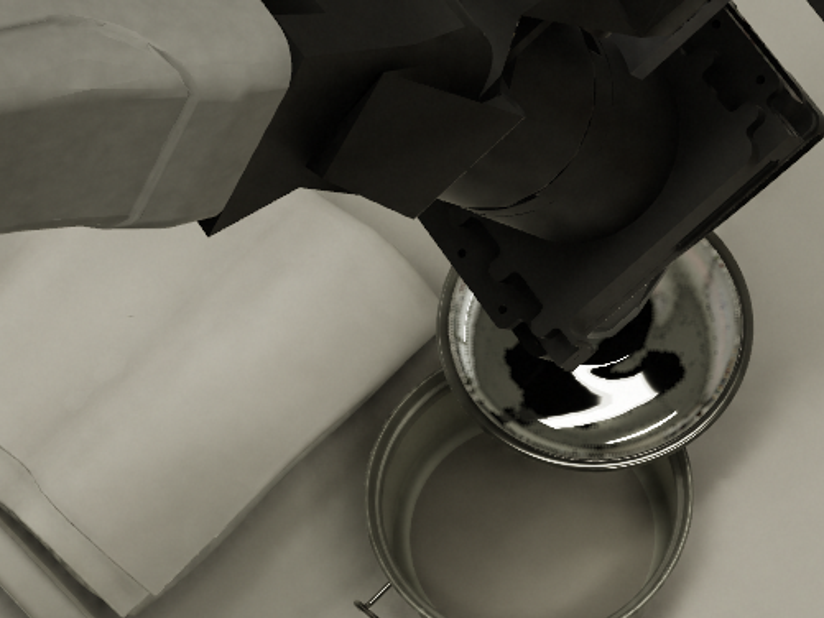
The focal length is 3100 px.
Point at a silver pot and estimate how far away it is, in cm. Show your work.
Location: (479, 572)
Edges: (363, 496), (657, 594)
Span in pixels = √((657 - 363)² + (594 - 496)²) = 310 px
Physical span ≈ 9.4 cm
Distance = focal length × physical span / span in pixels = 3100 × 9.4 / 310 = 94.0 cm
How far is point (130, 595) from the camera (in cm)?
95.4
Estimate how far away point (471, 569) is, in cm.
96.5
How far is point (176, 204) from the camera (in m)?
0.646
